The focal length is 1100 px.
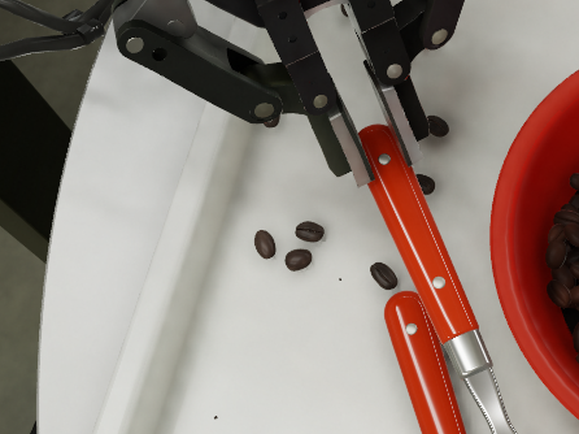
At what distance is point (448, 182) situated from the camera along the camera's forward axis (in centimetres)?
45.5

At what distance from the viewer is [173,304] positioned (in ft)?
1.427

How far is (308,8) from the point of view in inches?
13.76

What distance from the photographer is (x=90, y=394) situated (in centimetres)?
45.7

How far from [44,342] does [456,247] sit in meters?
0.170

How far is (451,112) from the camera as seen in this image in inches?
18.33

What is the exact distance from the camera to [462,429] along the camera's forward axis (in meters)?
0.413

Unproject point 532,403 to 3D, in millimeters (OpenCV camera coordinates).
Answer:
(92, 71, 420)

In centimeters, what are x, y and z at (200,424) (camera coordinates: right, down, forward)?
(-3.3, 7.8, 44.0)

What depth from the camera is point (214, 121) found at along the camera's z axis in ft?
1.486

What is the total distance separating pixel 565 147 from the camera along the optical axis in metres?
0.414

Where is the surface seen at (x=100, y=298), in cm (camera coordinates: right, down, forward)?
(-7.6, 3.2, 47.0)

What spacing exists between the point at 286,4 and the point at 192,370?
0.550ft

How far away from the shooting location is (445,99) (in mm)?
468
